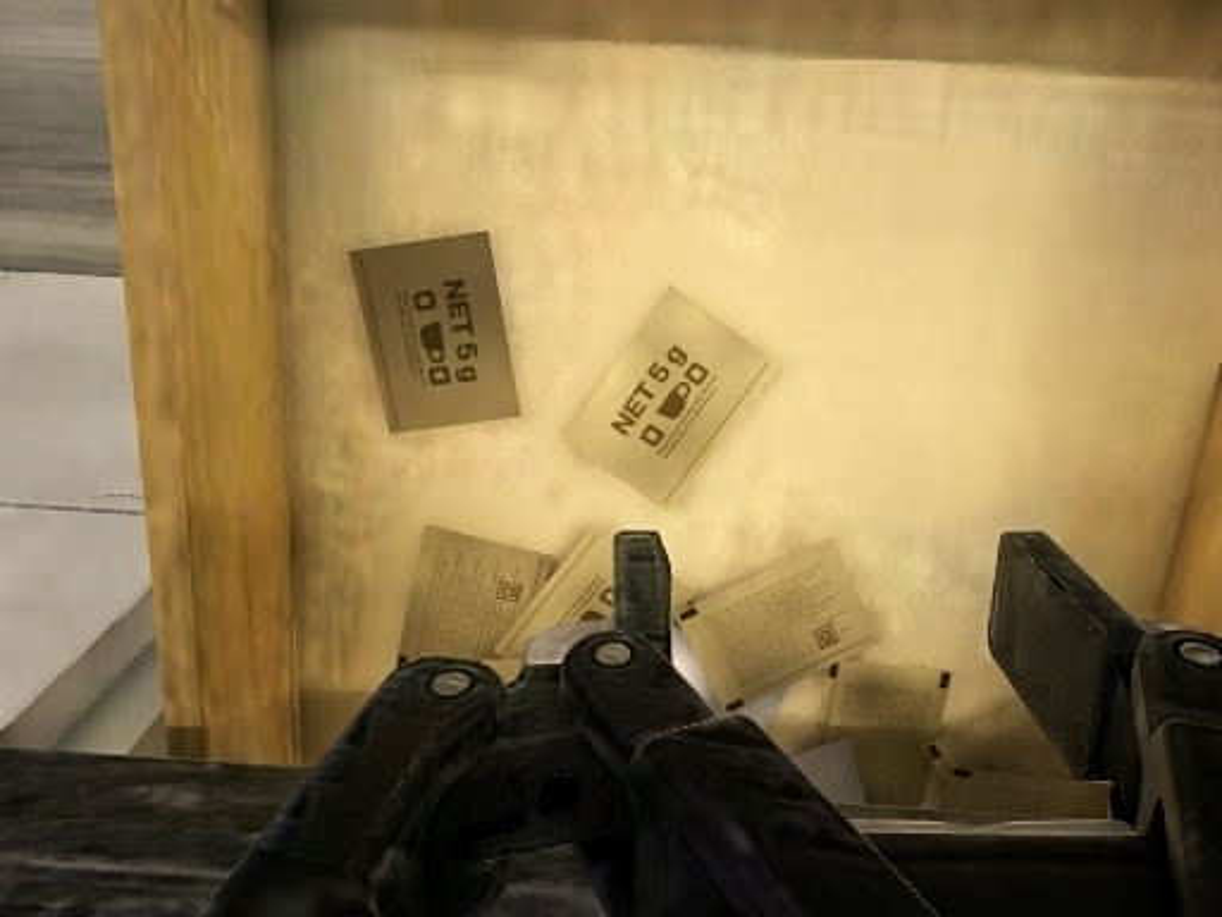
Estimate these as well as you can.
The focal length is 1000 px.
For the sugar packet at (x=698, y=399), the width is 4.4 cm.
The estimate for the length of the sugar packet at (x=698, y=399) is 6.4 cm.
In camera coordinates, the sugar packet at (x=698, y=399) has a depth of 33.4 cm.
